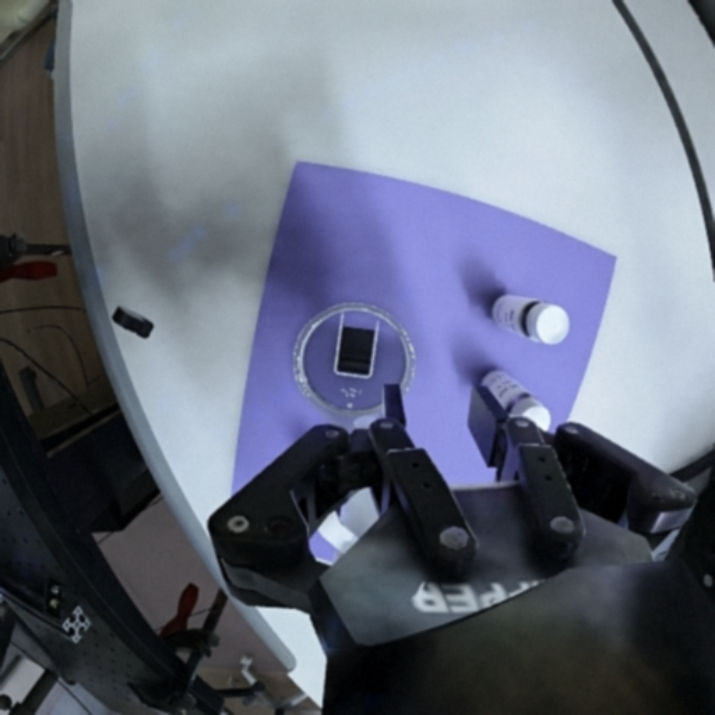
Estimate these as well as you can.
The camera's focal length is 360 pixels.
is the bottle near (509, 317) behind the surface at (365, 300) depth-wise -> No.
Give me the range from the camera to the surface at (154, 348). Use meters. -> 0.273 m.
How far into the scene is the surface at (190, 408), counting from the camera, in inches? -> 11.1 in.
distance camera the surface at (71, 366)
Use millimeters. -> 1065 mm.
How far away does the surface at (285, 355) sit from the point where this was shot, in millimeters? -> 266 mm.
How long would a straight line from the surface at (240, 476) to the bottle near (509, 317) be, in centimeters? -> 24.5 cm.
